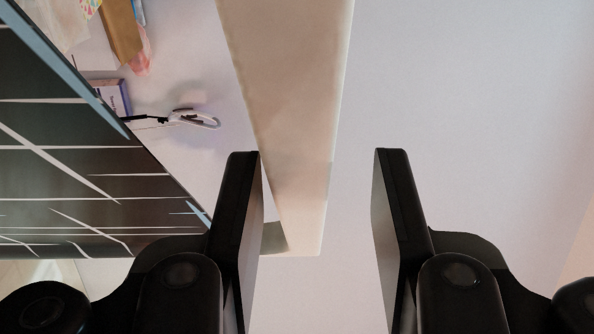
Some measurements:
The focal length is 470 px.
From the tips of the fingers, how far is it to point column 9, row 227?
12.9 cm

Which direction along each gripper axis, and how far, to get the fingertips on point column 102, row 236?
Left by 8.6 cm, down by 6.2 cm, forward by 5.0 cm

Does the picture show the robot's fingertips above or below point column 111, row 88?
Below

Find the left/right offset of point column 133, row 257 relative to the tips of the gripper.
Left by 8.5 cm

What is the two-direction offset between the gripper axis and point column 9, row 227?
Left by 11.3 cm, down by 4.8 cm

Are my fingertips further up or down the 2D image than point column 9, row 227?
Up

